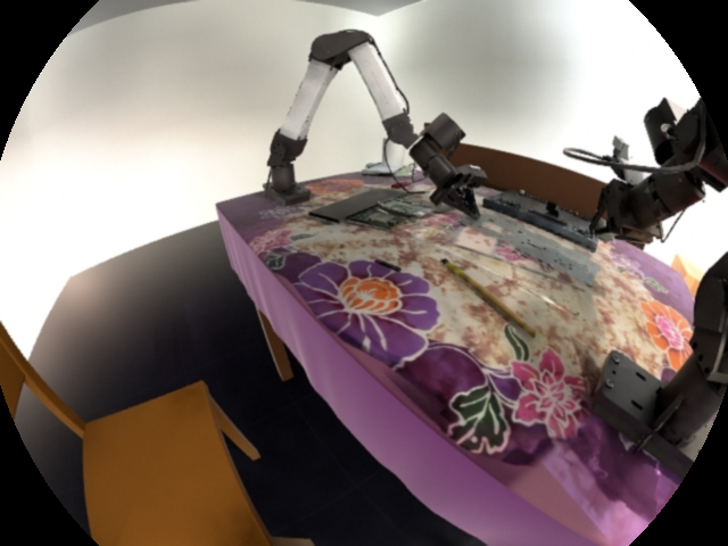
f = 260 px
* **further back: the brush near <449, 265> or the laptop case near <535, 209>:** The laptop case
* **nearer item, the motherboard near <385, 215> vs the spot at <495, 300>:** The spot at <495, 300>
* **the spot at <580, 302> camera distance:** 27.0 centimetres
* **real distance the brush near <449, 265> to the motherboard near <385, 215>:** 19.7 centimetres
